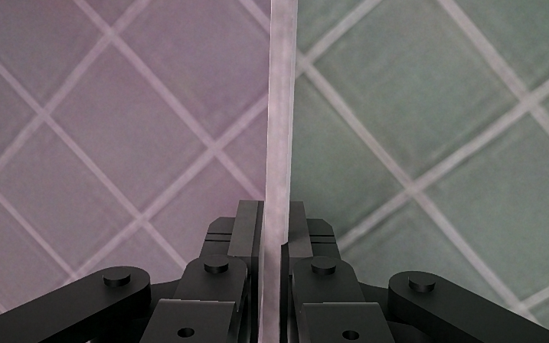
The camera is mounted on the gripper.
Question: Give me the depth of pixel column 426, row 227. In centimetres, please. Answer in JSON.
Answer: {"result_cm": 17.0}

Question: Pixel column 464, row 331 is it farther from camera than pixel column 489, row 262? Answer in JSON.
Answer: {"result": false}

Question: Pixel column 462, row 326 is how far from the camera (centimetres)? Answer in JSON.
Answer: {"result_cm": 9.6}

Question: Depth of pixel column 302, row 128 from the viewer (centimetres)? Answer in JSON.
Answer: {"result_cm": 17.1}

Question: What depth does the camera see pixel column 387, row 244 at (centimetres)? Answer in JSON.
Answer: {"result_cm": 17.5}

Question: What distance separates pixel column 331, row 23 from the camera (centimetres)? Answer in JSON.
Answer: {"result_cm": 15.9}

